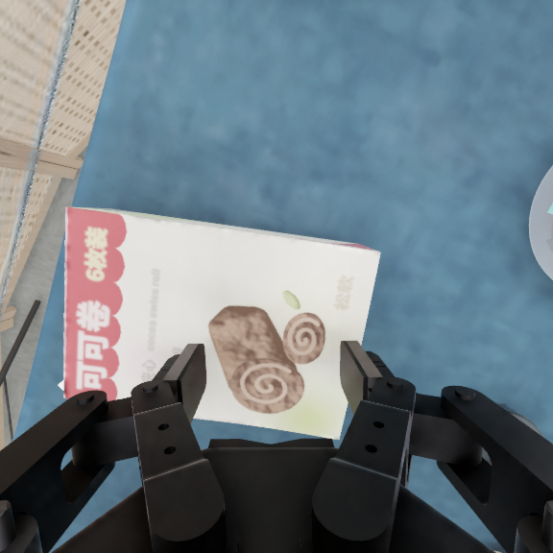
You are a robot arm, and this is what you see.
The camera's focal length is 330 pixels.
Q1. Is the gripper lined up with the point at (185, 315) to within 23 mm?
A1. No

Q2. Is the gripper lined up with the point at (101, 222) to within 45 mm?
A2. No

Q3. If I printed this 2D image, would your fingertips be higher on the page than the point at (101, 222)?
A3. No

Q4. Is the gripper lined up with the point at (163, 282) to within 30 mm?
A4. No

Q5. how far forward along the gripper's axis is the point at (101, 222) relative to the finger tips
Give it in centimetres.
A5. Around 1.7 cm

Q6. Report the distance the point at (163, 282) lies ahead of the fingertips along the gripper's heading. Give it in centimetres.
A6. Around 1.7 cm

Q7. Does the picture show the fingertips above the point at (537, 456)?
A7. Yes

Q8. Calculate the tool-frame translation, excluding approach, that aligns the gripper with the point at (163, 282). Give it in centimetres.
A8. 5.4 cm left, then 3.4 cm up

